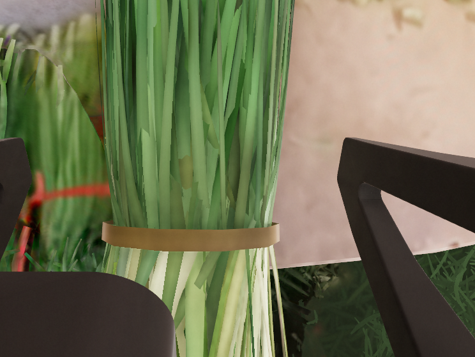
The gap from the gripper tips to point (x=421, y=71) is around 14.1 cm.
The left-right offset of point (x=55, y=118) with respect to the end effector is 9.2 cm left.
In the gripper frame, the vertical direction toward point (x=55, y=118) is down.
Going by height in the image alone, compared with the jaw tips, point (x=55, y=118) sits higher.
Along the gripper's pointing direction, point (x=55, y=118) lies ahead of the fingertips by 13.3 cm.
